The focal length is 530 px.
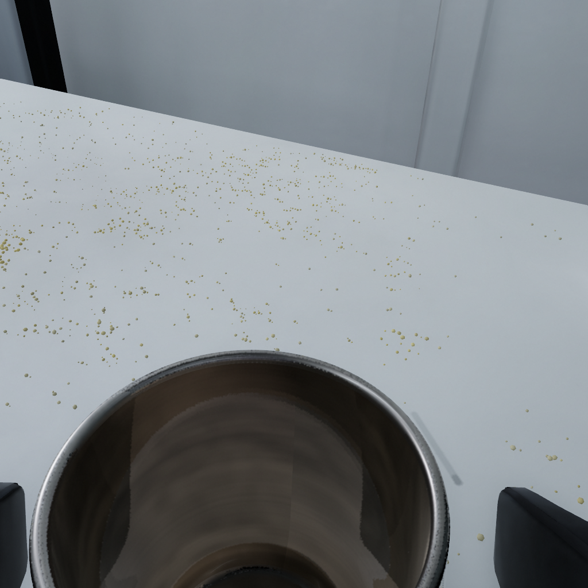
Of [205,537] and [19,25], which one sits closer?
[205,537]

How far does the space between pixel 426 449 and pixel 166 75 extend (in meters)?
1.073

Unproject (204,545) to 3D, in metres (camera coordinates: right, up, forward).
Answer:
(-0.025, -0.069, 0.146)

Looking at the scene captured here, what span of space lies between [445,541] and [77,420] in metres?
0.158

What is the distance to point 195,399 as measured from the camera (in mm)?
118

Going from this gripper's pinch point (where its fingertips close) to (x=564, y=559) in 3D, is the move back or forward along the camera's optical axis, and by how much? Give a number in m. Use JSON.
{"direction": "back", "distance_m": 0.024}

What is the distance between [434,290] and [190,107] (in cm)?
88.4

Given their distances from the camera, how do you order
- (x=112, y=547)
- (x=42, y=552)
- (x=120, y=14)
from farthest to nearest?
1. (x=120, y=14)
2. (x=112, y=547)
3. (x=42, y=552)

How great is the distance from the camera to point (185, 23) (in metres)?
0.956

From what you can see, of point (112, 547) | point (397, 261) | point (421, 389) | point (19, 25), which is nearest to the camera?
point (112, 547)

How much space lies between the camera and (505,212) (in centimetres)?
36.2

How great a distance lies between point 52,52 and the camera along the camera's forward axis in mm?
1146

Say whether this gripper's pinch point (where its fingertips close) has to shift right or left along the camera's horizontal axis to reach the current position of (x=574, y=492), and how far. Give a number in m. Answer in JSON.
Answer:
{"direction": "right", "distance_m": 0.100}

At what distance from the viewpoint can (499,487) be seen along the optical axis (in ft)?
0.589

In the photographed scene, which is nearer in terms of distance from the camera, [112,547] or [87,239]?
[112,547]

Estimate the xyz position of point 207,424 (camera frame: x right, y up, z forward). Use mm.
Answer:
(-20, -30, 124)

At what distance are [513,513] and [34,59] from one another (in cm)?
136.3

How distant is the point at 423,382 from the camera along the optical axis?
0.726ft

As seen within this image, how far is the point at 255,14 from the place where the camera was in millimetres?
884

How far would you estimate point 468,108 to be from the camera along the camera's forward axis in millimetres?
792

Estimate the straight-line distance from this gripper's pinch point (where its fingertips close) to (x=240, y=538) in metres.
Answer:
0.040

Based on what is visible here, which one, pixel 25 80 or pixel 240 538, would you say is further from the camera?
pixel 25 80

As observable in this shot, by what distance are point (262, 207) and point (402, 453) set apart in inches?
10.86

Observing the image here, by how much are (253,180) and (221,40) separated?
0.656m

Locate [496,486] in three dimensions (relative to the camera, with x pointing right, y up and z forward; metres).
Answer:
(0.069, -0.065, 0.180)

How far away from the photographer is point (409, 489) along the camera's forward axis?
10.1cm

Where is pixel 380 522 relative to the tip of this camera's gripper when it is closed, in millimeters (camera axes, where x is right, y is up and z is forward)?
(25, -1, 4)
